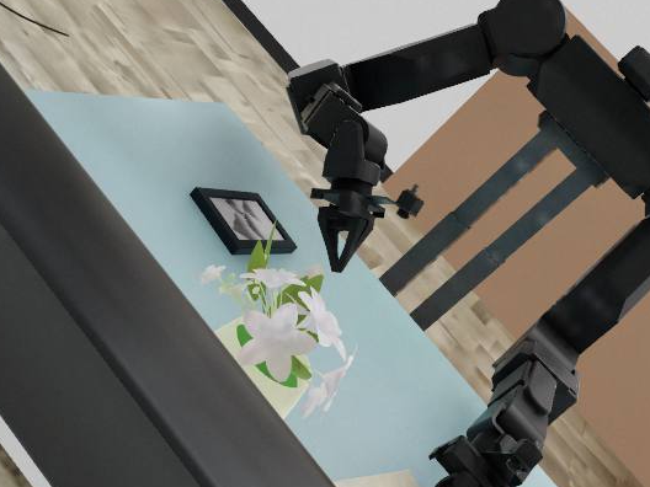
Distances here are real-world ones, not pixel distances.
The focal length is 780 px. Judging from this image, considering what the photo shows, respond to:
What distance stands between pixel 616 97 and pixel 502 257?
0.368 m

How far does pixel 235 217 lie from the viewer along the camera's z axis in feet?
3.615

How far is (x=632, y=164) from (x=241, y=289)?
0.756m

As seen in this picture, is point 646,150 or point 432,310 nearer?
point 646,150

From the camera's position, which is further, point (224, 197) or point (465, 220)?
point (465, 220)

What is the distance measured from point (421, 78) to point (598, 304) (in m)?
0.465

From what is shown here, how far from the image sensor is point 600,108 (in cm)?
123.7

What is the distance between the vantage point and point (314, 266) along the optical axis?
2.680 ft

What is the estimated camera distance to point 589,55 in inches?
48.58

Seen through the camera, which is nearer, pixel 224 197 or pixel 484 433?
pixel 484 433

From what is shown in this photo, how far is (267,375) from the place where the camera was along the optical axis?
78.3 centimetres

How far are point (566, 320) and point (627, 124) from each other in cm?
32.5

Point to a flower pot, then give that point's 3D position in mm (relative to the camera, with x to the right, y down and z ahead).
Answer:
(251, 348), at (-67, 96, 707)

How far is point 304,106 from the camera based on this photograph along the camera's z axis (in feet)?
3.981

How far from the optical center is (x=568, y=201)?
139.8cm

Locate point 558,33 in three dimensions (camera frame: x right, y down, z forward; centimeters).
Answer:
(37.6, -33.8, 125.1)

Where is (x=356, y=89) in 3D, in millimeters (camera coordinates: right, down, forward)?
(54, -268, 1351)

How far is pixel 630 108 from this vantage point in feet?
4.002
